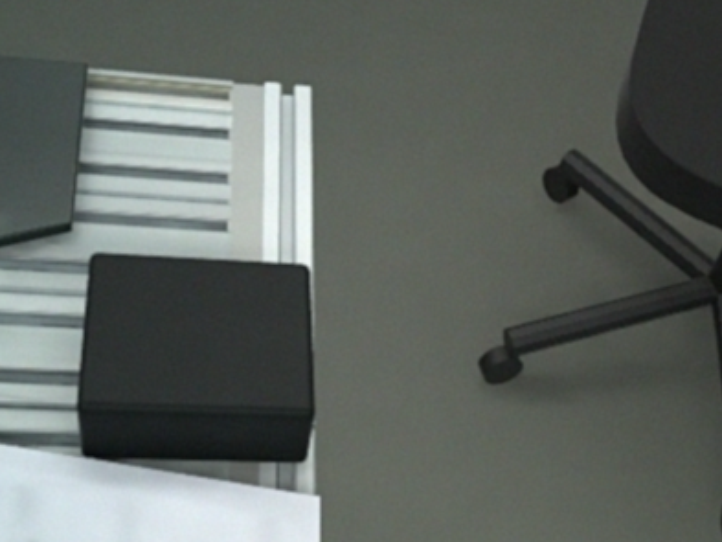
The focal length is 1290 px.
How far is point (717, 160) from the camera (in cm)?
132.0
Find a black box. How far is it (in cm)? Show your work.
Position in the image: (199, 383)
Opposite edges: (80, 355), (314, 361)
Span in pixels = √((314 − 80)² + (361 − 355)²) = 234 px
Actual span ≈ 11.9 cm
Distance from the camera = focal length × actual span ÷ span in pixels = 1290 × 11.9 ÷ 234 = 65.6 cm
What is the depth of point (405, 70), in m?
2.027
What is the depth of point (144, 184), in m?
0.799
